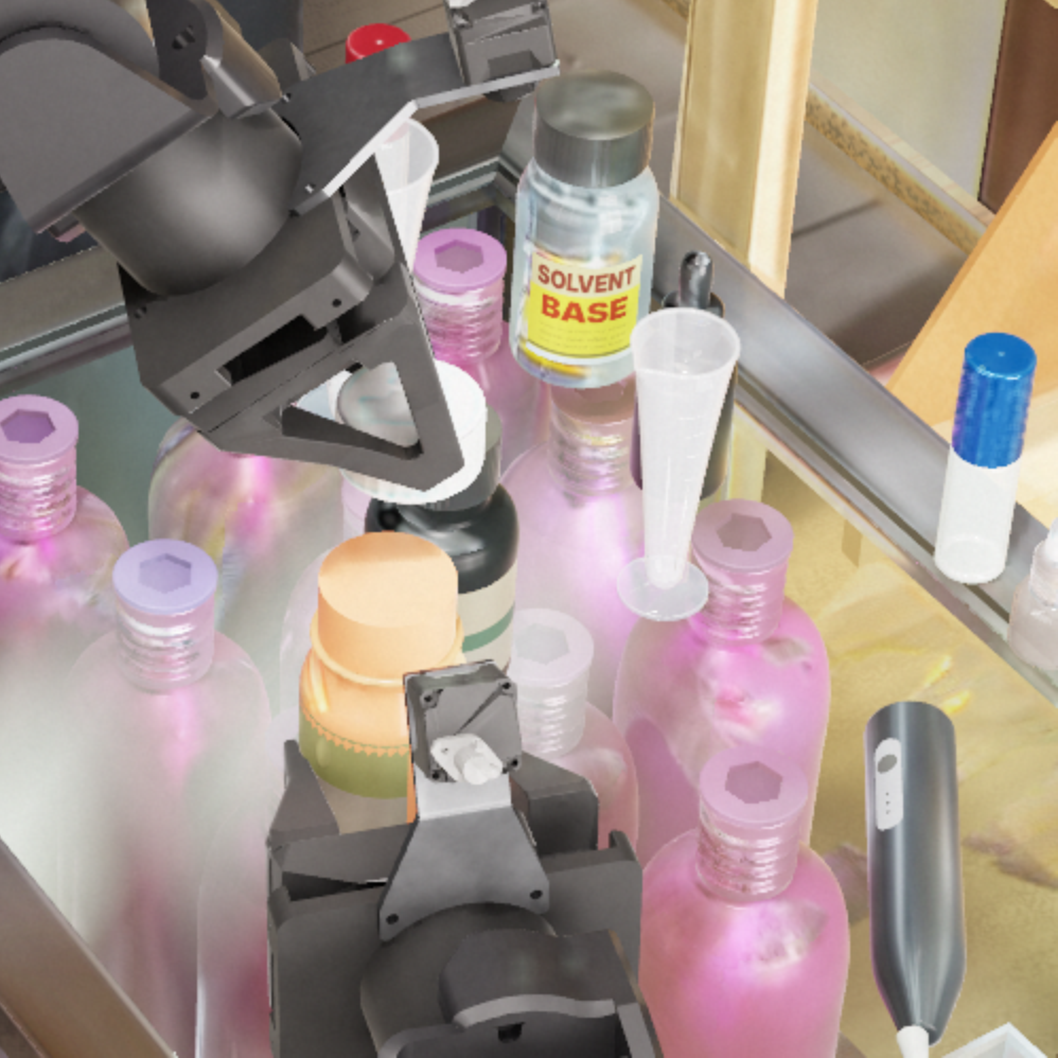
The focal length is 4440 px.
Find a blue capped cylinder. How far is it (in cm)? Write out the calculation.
Location: (961, 558)
Edges: (941, 510), (1010, 521)
Apparent size = √((1010 - 941)² + (521 - 510)²) = 70 px
Physical size ≈ 2.4 cm
Distance = focal length × physical size / apparent size = 4440 × 2.4 / 70 = 152.2 cm
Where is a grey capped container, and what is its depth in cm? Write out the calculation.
Location: (558, 230)
Edges: (513, 269), (650, 279)
Apparent size = √((650 - 513)² + (279 - 269)²) = 137 px
Physical size ≈ 5.0 cm
Distance = focal length × physical size / apparent size = 4440 × 5.0 / 137 = 162.0 cm
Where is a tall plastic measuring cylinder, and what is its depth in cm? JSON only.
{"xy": [696, 342], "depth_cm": 149.2}
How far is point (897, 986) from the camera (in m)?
1.379
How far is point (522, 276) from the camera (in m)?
1.610
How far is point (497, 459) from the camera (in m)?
1.449
